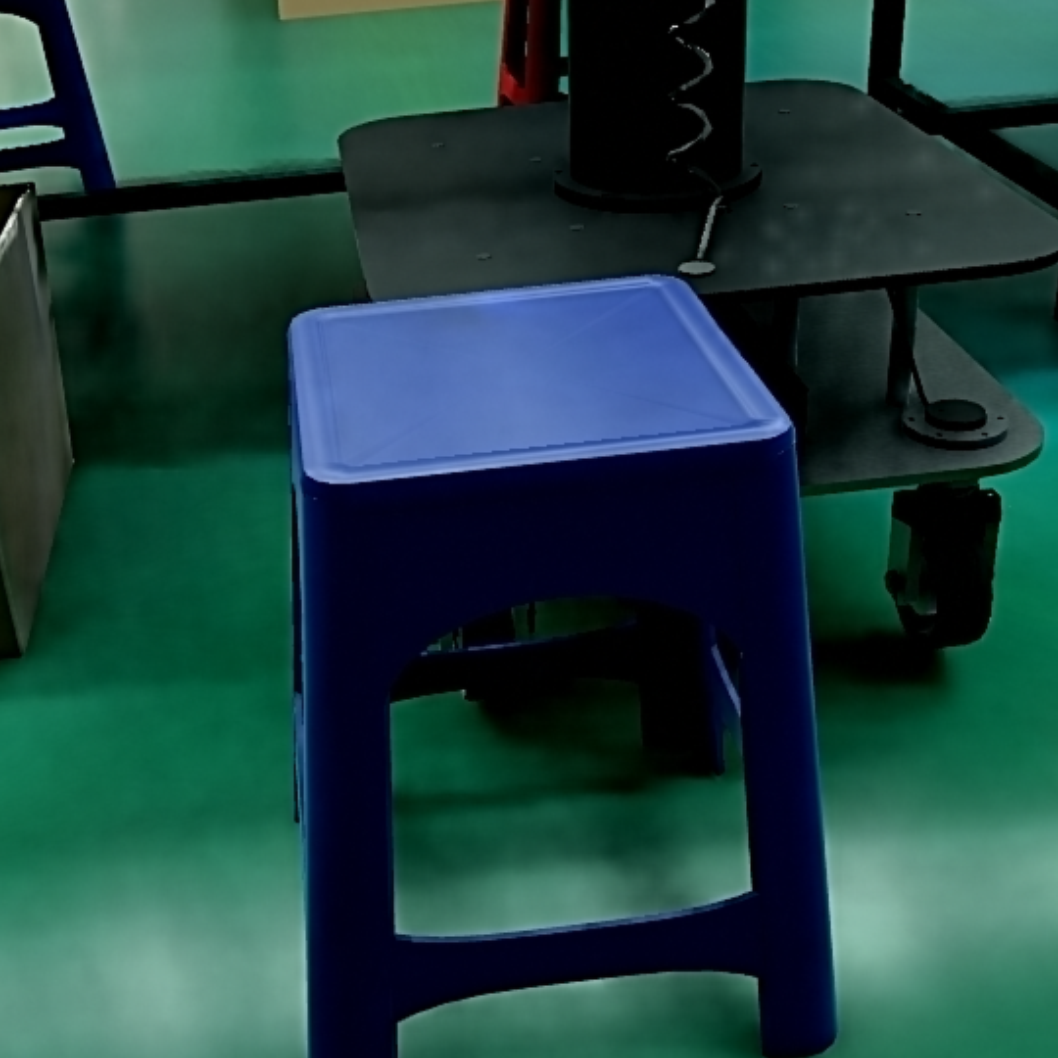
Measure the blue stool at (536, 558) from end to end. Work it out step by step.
Actual span ≈ 46.4 cm
Endpoints: (517, 288), (568, 983)
Apparent span = √((568 − 517)² + (983 − 288)²) = 697 px
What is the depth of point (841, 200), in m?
1.359
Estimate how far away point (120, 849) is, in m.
1.291
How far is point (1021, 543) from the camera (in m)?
1.616
